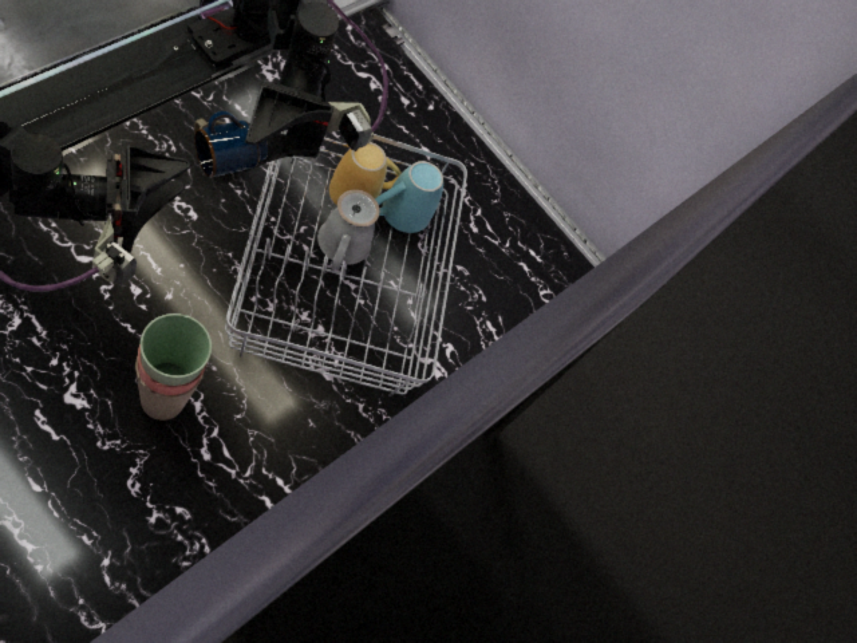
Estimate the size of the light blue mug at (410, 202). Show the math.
Real span ≈ 12.2 cm
Opposite edges: (389, 223), (441, 173)
Span in pixels = √((441 - 389)² + (223 - 173)²) = 72 px
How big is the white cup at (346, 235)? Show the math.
Real span ≈ 12.6 cm
Opposite edges: (331, 267), (368, 193)
Span in pixels = √((368 - 331)² + (267 - 193)²) = 83 px
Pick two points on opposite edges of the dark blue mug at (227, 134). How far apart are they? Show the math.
Real span ≈ 8.0 cm
Opposite edges: (222, 111), (237, 171)
Span in pixels = √((237 - 222)² + (171 - 111)²) = 62 px
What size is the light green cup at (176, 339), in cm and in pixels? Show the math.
Real span ≈ 9.2 cm
Opposite edges: (176, 313), (176, 385)
Span in pixels = 385 - 313 = 72 px
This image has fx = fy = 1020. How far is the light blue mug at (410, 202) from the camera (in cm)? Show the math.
Distance from the camera = focal length · real span / span in pixels = 1020 · 12.2 / 72 = 172.8 cm
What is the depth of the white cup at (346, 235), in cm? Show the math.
Distance from the camera = focal length · real span / span in pixels = 1020 · 12.6 / 83 = 154.8 cm
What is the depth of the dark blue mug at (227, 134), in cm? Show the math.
Distance from the camera = focal length · real span / span in pixels = 1020 · 8.0 / 62 = 131.6 cm
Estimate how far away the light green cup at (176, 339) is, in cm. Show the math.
Distance from the camera = focal length · real span / span in pixels = 1020 · 9.2 / 72 = 130.3 cm
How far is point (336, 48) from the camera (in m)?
1.82
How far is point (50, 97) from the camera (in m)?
1.59
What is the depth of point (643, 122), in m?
1.62
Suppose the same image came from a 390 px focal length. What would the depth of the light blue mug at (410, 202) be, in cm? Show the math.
Distance from the camera = focal length · real span / span in pixels = 390 · 12.2 / 72 = 66.1 cm
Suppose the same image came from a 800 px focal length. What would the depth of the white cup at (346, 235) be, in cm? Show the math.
Distance from the camera = focal length · real span / span in pixels = 800 · 12.6 / 83 = 121.4 cm
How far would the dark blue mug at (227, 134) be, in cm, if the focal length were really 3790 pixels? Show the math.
Distance from the camera = focal length · real span / span in pixels = 3790 · 8.0 / 62 = 489.0 cm
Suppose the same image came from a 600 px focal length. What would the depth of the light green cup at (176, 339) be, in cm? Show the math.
Distance from the camera = focal length · real span / span in pixels = 600 · 9.2 / 72 = 76.7 cm
